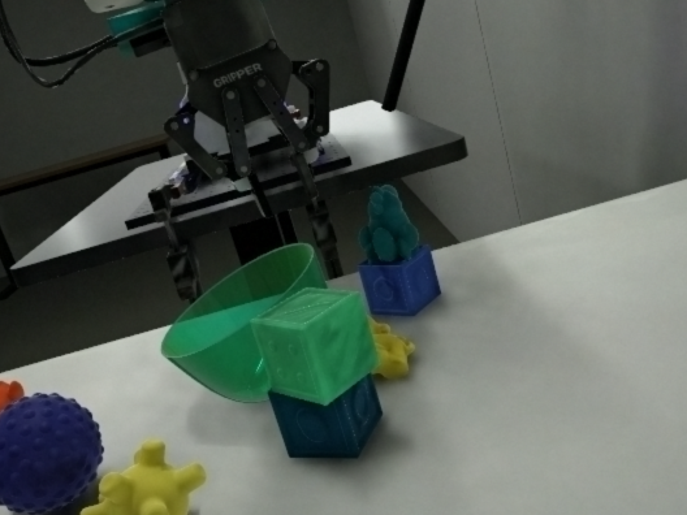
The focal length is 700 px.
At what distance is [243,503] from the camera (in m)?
0.454

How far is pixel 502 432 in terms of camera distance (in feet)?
1.485

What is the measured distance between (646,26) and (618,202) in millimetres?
386

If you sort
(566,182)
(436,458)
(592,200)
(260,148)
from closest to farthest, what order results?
1. (436,458)
2. (260,148)
3. (592,200)
4. (566,182)

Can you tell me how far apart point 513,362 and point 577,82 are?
99.6cm

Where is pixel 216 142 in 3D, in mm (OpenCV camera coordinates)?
(-180, -163, 985)

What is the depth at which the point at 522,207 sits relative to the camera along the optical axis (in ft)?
6.630

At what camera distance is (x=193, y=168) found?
98.8 cm

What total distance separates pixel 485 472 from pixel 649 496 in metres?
0.092

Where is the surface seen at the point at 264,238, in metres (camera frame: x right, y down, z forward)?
(-0.117, -0.028, 1.032)

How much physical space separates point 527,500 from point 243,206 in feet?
1.863

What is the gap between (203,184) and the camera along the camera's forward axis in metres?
1.029

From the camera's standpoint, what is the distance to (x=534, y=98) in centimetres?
165.1

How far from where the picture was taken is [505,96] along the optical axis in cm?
187.8

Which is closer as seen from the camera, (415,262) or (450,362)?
(450,362)

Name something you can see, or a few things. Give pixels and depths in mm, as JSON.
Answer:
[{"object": "teal toy", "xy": [390, 223], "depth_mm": 663}, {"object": "blue cube", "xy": [410, 282], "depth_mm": 666}, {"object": "green cube", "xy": [293, 336], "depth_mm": 428}]

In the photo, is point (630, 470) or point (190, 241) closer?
point (630, 470)

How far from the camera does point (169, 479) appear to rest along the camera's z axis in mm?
417
